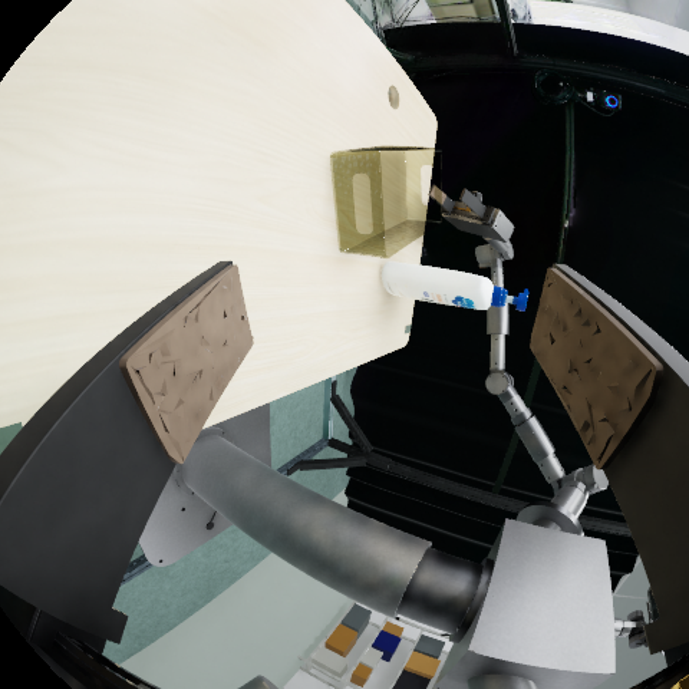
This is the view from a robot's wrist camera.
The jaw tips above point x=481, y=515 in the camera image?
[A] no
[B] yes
B
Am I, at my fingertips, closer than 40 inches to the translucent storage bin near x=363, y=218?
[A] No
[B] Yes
B
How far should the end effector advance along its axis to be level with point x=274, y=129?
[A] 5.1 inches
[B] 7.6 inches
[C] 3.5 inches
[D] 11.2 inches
D
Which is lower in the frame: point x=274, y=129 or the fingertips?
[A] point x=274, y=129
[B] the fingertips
B
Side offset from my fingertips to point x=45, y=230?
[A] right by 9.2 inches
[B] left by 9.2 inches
B
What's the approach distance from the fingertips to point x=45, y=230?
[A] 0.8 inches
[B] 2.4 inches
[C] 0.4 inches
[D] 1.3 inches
B
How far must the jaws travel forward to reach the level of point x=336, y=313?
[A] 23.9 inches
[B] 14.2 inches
B
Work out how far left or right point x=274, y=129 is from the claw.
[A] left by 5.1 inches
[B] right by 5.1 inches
A
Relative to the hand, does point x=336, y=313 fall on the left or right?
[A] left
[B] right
A
